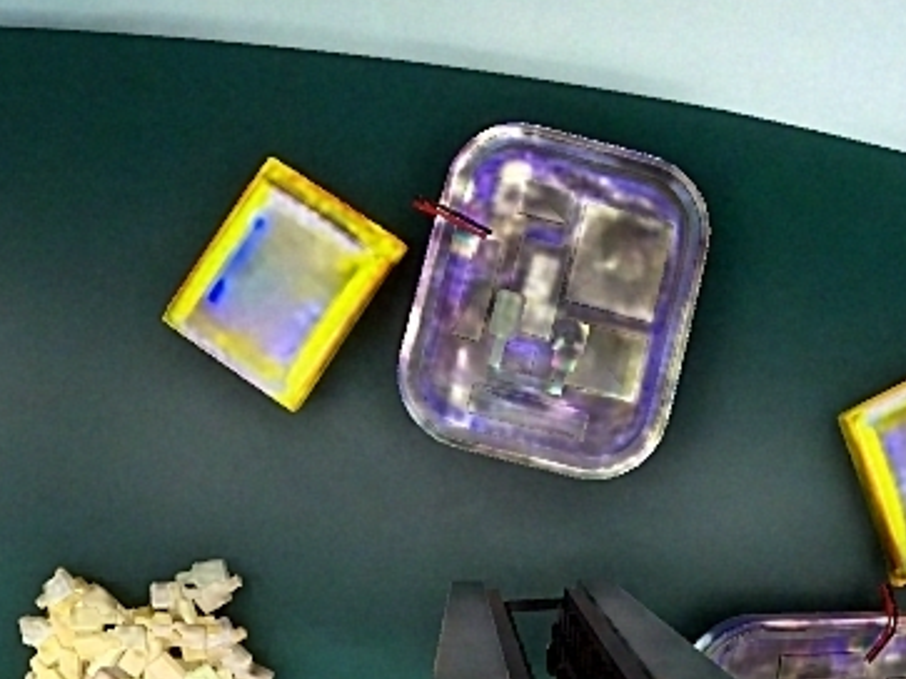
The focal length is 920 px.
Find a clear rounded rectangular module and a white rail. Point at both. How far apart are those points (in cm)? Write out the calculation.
Clear rounded rectangular module: at (592, 230), depth ≈ 13.7 cm
White rail: at (899, 46), depth ≈ 14.5 cm
Difference across the image ≈ 6.9 cm
Depth difference = 14.5 − 13.7 = 0.8 cm
Total distance = √(difference across the image² + depth difference²) = √(6.9² + 0.8²) = 6.9 cm
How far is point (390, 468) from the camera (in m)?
0.14
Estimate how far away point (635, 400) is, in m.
0.14
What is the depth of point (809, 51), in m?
0.14
